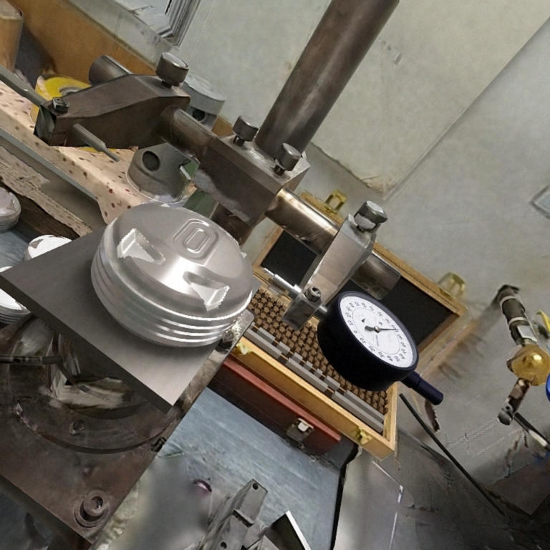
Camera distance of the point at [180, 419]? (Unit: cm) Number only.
30.6
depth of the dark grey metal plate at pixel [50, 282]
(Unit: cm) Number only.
19.6
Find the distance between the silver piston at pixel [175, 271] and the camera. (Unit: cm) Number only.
18.3
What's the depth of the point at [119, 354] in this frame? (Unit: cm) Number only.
18.8
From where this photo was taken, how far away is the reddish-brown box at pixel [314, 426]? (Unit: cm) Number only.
62.3
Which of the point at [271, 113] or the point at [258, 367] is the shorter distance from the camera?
point at [271, 113]
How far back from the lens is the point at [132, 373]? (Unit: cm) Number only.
18.4
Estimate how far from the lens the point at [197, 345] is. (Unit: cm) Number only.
20.2
